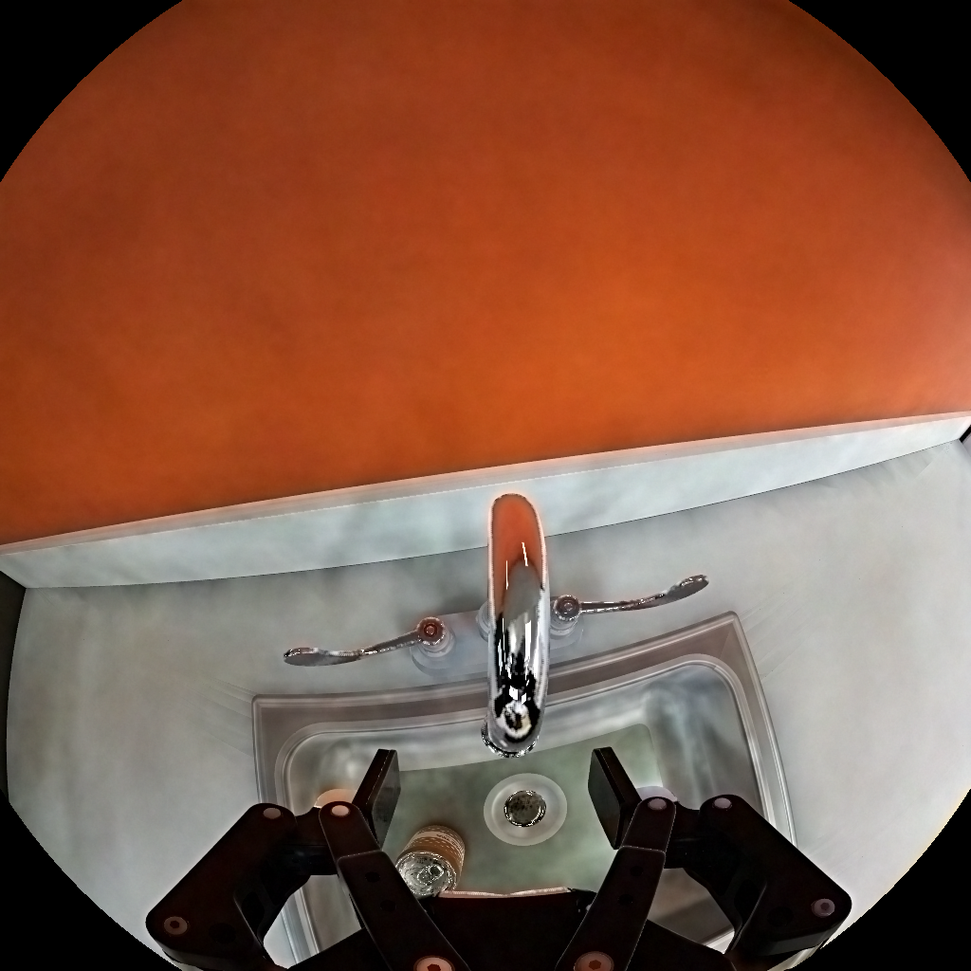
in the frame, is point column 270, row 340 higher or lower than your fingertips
higher
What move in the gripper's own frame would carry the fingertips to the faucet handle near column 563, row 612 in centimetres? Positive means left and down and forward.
(-5.4, -2.6, +14.9)
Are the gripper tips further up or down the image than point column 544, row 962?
up
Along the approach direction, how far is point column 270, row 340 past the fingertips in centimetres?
3.9
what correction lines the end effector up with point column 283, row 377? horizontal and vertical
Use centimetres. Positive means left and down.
(+12.2, -17.5)
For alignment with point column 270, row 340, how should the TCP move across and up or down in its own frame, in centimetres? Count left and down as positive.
(+12.0, -18.8)
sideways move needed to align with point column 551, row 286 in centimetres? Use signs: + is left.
-3.1
